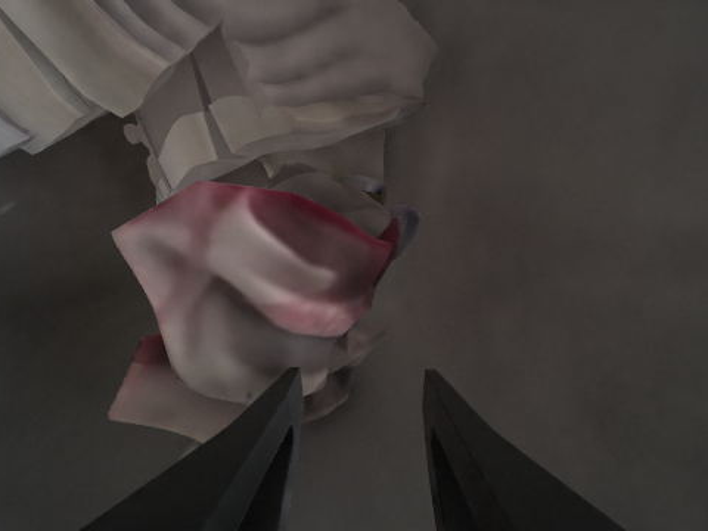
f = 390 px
The cloth seen at column 205, row 270 has a depth from the camera of 9.1 cm.
The direct distance between the cloth seen at column 205, row 270 and pixel column 239, row 455 works out to 4.3 cm.
Between pixel column 239, row 455 and pixel column 12, row 77, the one that comes first in depth is pixel column 239, row 455.
Relative to the camera, pixel column 198, row 19 sits at a depth of 11.8 cm.
